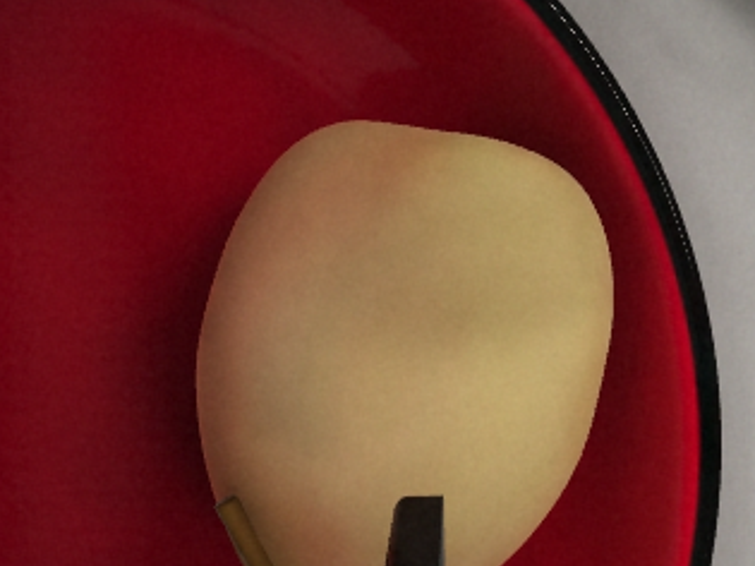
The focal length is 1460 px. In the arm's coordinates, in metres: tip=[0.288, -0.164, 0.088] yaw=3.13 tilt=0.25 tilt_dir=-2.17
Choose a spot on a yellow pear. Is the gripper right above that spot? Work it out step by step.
Yellow pear: pixel (315, 334)
Where the gripper would land: (642, 450)
Gap right in the picture ≈ -0.061 m
Gap up in the picture ≈ 0.025 m
Picture right, in the arm's axes = (cos(yaw), sin(yaw)) = (cos(3.13), sin(3.13)) = (-1.000, 0.012)
Picture up, in the arm's axes = (-sin(yaw), cos(yaw)) = (-0.012, -1.000)
Move = gap right · picture right + gap up · picture up = -0.061 · (-1.000, 0.012) + 0.025 · (-0.012, -1.000) = (0.061, -0.026) m
Goal = tip + move = (0.288, -0.164) + (0.061, -0.026) = (0.349, -0.190) m
Distance to move = √(0.061² + (-0.026)²) = 0.066 m
Lined up (within 0.02 m)? 0.066 ≥ 0.02, so no
